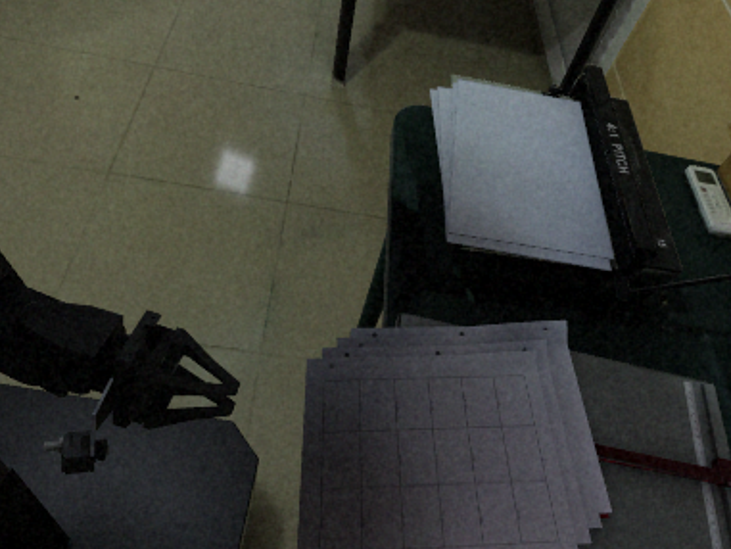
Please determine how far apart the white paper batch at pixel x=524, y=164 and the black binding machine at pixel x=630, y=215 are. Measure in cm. 17.1
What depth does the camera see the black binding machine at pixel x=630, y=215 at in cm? 79.6
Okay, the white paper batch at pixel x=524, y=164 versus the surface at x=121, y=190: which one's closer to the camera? white paper batch at pixel x=524, y=164
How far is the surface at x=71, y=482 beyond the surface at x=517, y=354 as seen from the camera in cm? 34.0
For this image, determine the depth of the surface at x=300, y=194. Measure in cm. 184.4
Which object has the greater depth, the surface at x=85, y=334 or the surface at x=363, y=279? surface at x=363, y=279
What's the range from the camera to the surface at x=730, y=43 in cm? 134.7
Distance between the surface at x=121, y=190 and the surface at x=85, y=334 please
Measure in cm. 128.7
